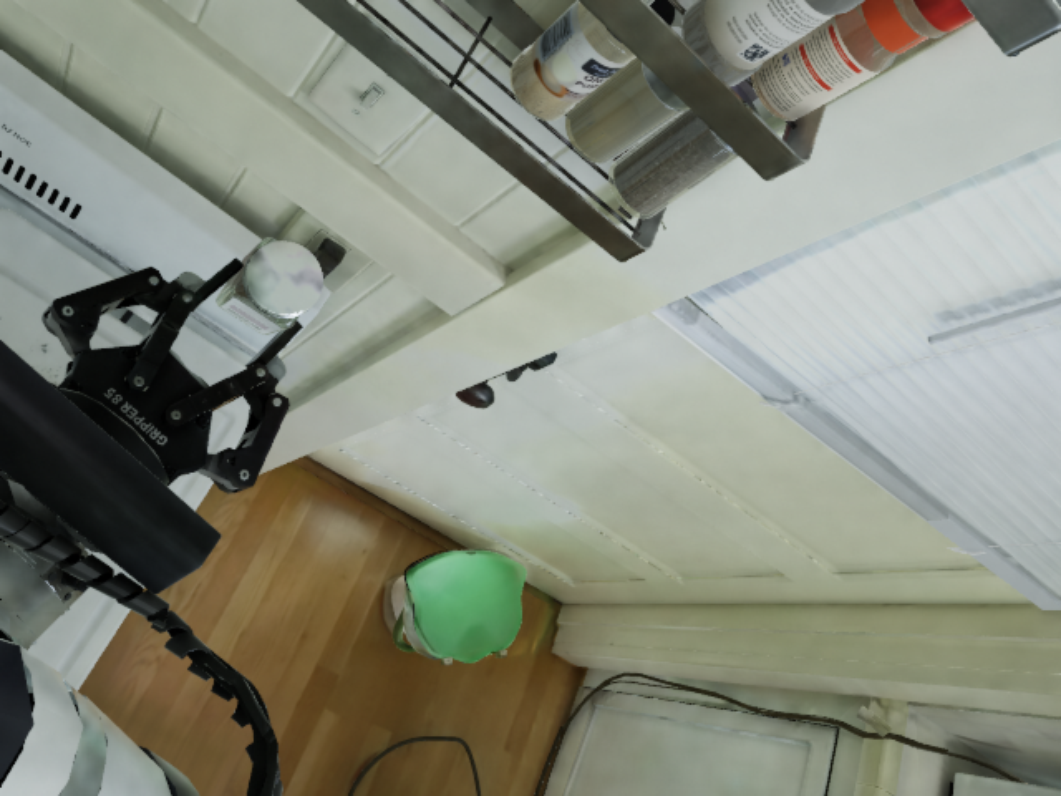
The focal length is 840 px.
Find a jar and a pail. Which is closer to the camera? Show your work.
Jar: at (658, 179), depth ≈ 51.0 cm
Pail: at (436, 609), depth ≈ 168.4 cm
Compare the depths: 51.0 < 168.4
Answer: jar
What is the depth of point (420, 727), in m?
1.86
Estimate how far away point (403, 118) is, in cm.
62.9
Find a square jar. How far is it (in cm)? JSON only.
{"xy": [285, 277], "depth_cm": 46.7}
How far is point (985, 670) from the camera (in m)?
1.21
